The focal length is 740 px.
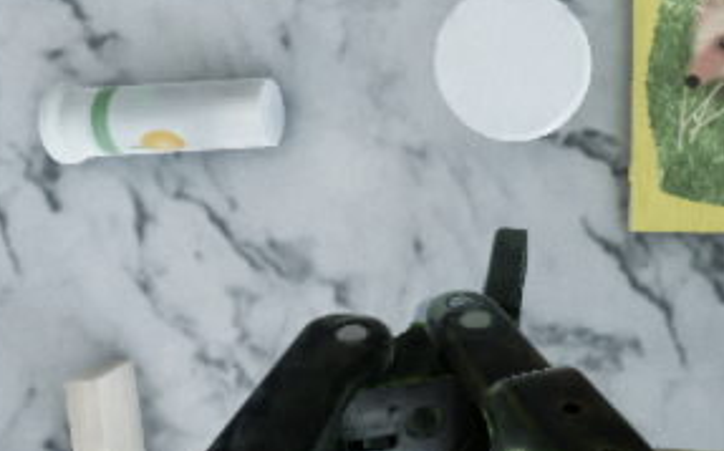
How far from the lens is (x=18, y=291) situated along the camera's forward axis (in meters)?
0.380

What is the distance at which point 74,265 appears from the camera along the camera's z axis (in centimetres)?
37.1

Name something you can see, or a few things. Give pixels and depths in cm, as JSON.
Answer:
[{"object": "white tube", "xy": [117, 114], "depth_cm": 32.1}]

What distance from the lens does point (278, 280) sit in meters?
0.348

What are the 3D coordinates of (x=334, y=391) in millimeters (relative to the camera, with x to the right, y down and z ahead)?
(-3, 21, 104)

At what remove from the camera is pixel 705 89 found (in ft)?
0.914

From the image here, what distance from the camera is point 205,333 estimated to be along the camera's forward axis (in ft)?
1.182

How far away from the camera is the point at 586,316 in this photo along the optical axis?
1.033 ft

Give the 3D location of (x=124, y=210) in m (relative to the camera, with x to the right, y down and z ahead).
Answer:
(-0.101, -0.009, 0.361)

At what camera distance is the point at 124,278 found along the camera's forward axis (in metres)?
0.366

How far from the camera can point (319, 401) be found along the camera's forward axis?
10.1 cm
